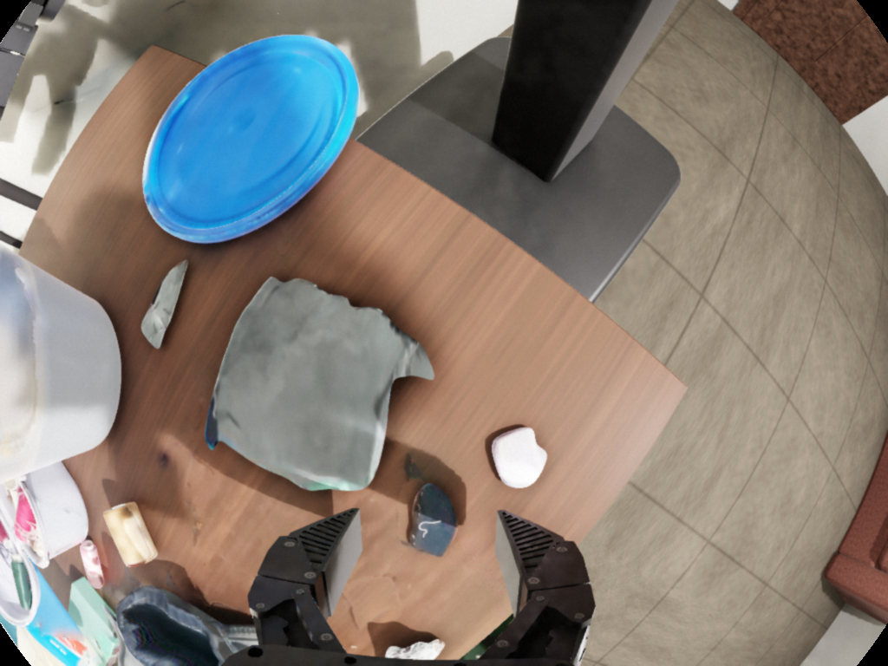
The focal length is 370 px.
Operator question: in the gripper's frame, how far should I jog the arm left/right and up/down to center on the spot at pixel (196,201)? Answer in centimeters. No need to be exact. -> The in-plane displacement from the gripper axis to the spot at pixel (196,201) amounts to 17 centimeters to the left and 21 centimeters up.
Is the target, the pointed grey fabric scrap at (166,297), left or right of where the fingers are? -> Left for the pointed grey fabric scrap at (166,297).
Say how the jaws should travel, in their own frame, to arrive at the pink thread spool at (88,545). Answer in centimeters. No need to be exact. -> It's 34 centimeters to the left, 10 centimeters down and 1 centimeter forward in the gripper's frame.
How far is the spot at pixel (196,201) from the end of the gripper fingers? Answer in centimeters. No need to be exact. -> About 27 centimeters.
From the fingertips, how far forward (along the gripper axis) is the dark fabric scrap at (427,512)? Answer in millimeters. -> About 7 millimeters, forward only.
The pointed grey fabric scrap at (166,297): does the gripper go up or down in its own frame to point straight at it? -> It's up.
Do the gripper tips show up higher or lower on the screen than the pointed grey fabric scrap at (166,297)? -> In the camera image, the gripper tips appear lower than the pointed grey fabric scrap at (166,297).
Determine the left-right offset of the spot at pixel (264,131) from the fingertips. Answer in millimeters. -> 121 millimeters to the left, approximately.
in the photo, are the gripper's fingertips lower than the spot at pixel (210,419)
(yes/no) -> Yes.
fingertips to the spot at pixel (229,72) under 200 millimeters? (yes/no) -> no
